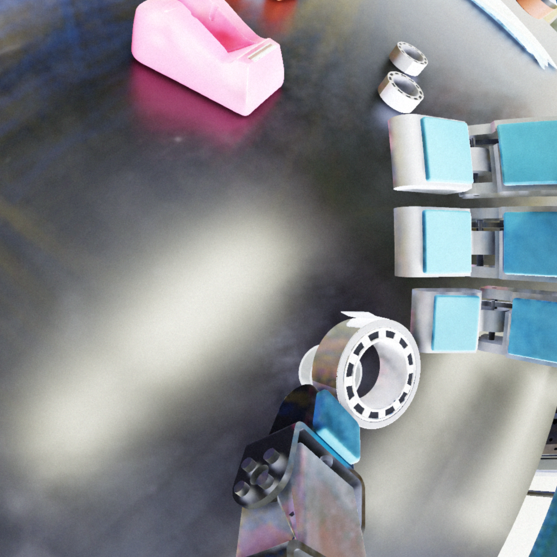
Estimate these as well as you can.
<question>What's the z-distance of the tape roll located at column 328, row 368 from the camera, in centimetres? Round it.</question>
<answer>12</answer>
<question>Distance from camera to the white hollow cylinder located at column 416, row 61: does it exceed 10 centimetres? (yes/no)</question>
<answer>yes</answer>
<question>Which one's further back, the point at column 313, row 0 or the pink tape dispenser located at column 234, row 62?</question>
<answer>point at column 313, row 0</answer>
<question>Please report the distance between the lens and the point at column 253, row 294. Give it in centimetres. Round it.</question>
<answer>17</answer>
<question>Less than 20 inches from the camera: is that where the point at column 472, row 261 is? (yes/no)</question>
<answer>yes</answer>
